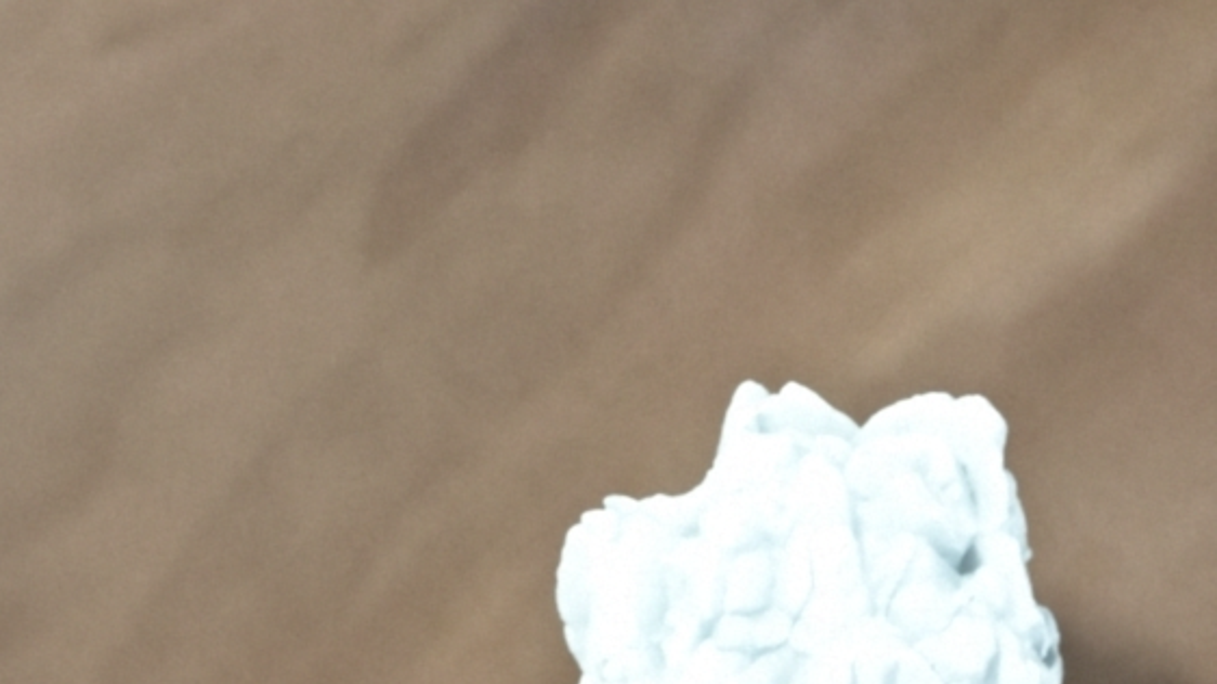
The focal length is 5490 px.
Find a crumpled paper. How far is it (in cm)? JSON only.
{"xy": [880, 613], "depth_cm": 73.9}
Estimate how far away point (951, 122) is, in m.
0.819
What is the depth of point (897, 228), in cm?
81.7
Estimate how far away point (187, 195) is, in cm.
82.5
